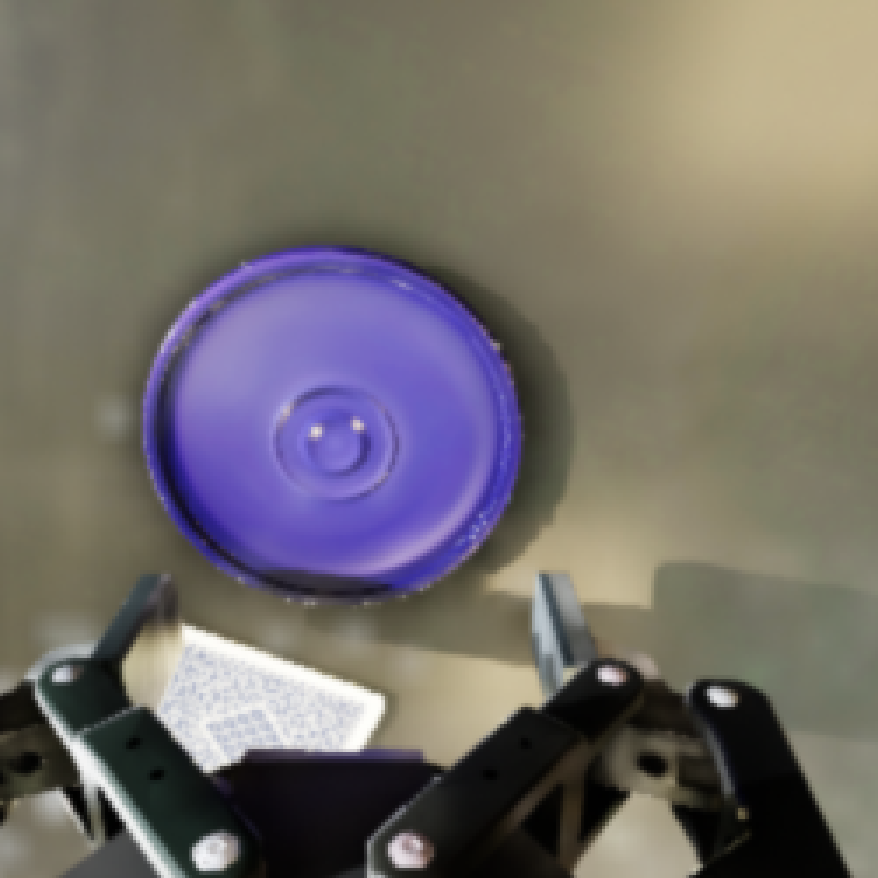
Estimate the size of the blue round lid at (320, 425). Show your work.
Actual size ≈ 8.7 cm
Edge pixels: (143, 425), (520, 425)
Apparent size = 520 - 143 = 377 px
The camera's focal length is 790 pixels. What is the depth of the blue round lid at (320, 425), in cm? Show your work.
Depth = focal length * actual size / apparent size = 790 * 8.7 / 377 = 18.2 cm
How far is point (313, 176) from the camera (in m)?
0.168
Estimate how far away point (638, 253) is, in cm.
17.5
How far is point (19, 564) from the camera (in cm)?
20.6
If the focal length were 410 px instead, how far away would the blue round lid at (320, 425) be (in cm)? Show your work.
Depth = focal length * actual size / apparent size = 410 * 8.7 / 377 = 9.5 cm
